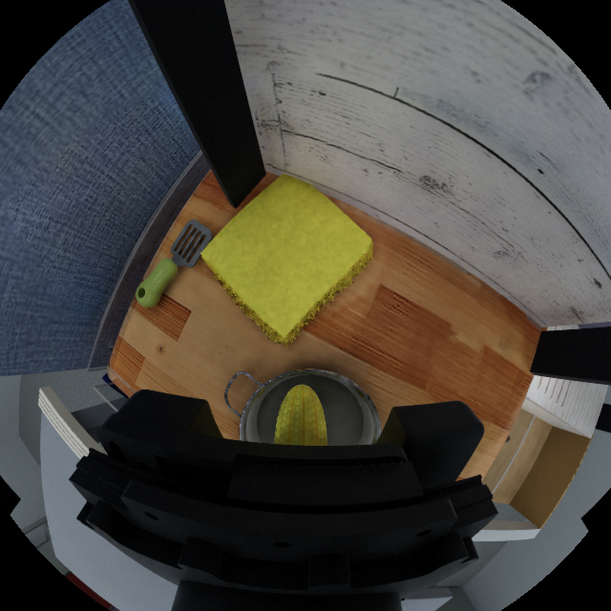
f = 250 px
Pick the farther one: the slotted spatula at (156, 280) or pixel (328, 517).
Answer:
The slotted spatula at (156, 280).
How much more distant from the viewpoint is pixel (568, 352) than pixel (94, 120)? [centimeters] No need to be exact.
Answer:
Around 4 centimeters.
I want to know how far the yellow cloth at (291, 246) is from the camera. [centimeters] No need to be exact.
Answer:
Around 19 centimeters.
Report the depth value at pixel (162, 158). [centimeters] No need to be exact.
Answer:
Around 17 centimeters.
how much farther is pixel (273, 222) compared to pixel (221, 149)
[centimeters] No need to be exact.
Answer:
Around 6 centimeters.
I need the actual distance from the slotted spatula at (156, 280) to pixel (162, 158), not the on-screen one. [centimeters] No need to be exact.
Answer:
Around 11 centimeters.
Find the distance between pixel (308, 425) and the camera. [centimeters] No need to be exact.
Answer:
Around 13 centimeters.
